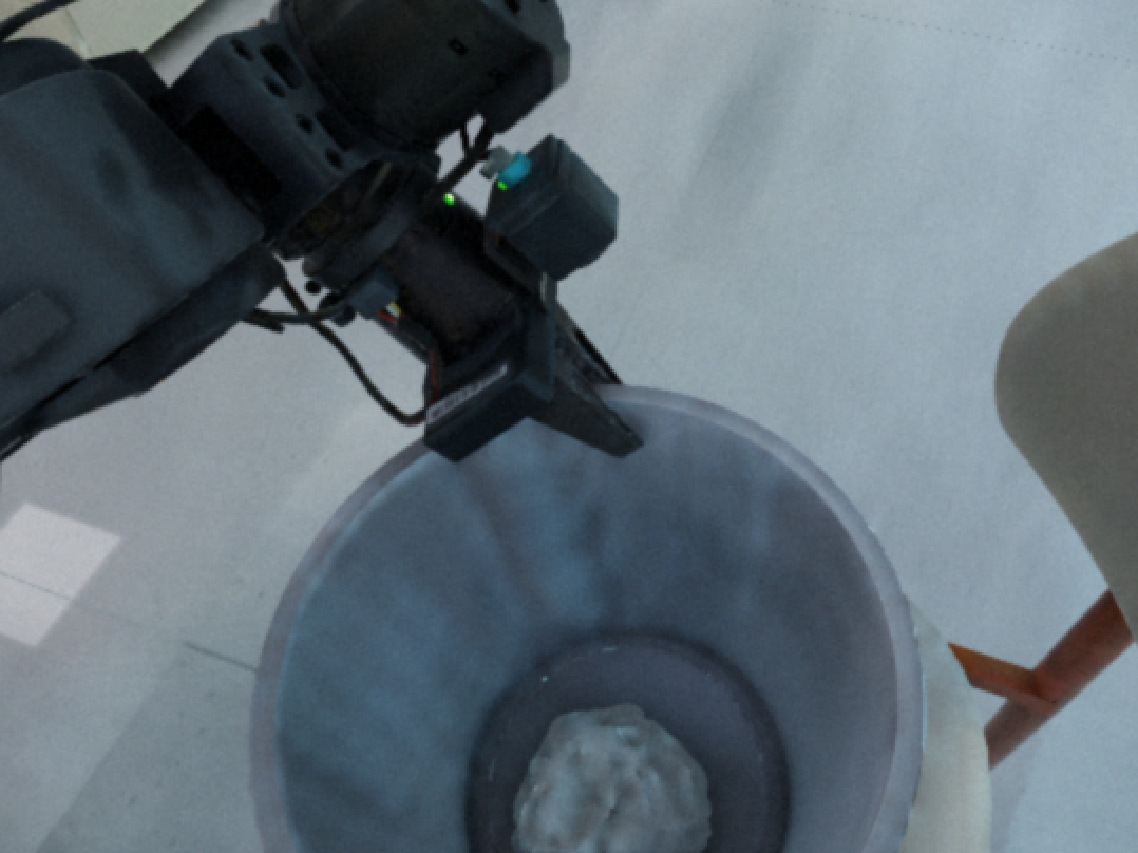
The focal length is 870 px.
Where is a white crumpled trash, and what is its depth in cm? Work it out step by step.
Position in the image: (585, 788)
Opposite edges: (515, 795), (707, 795)
Size in pixels = 707 - 515 = 192 px
True size ≈ 9.7 cm
Depth = focal length × true size / size in pixels = 870 × 9.7 / 192 = 44.0 cm
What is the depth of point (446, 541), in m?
0.39
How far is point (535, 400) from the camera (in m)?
0.29
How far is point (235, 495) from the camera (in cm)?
115.0
